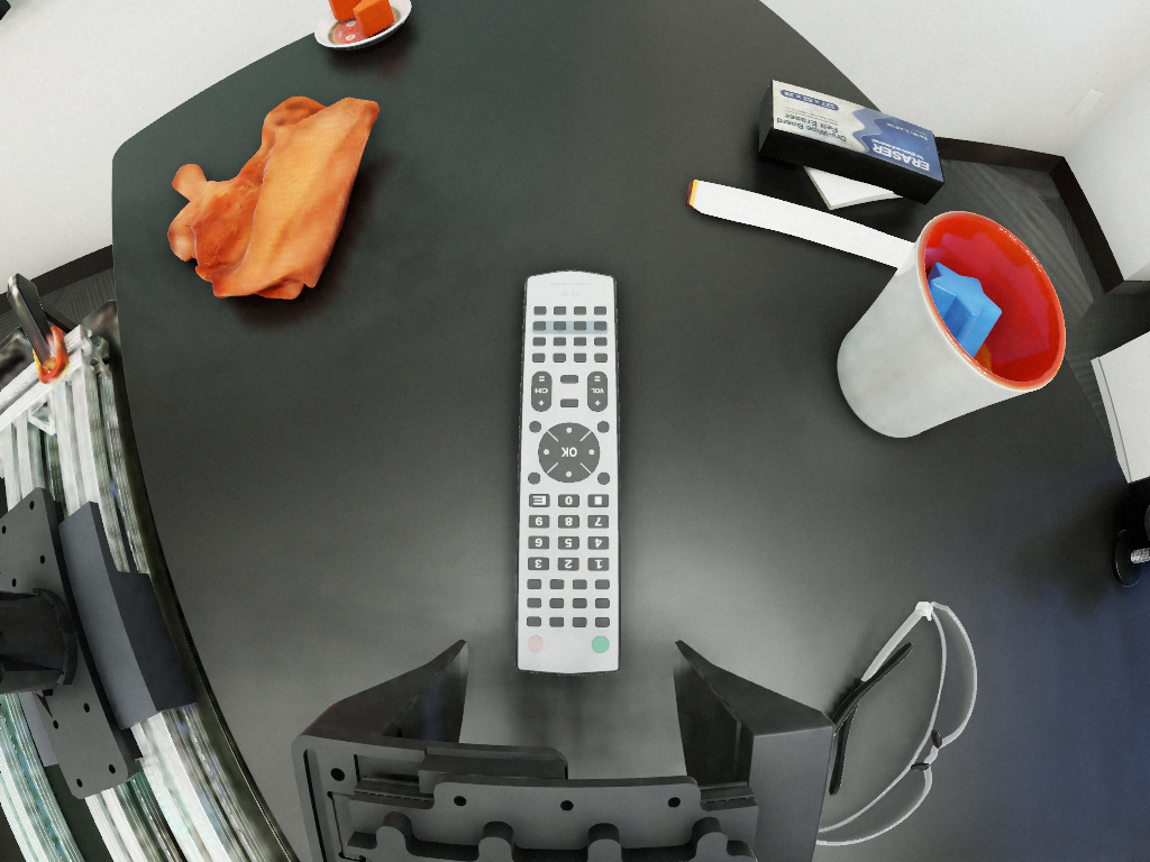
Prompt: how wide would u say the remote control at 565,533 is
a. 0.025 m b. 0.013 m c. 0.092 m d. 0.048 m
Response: d.

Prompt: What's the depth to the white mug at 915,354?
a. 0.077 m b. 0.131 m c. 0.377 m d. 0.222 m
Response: d.

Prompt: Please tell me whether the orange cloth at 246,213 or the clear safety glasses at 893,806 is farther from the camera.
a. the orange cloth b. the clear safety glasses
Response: a.

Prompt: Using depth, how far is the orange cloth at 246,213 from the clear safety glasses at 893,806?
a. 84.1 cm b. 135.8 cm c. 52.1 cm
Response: c.

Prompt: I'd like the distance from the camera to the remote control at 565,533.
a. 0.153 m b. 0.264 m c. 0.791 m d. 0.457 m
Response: b.

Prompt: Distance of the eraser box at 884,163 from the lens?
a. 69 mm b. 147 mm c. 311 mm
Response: c.

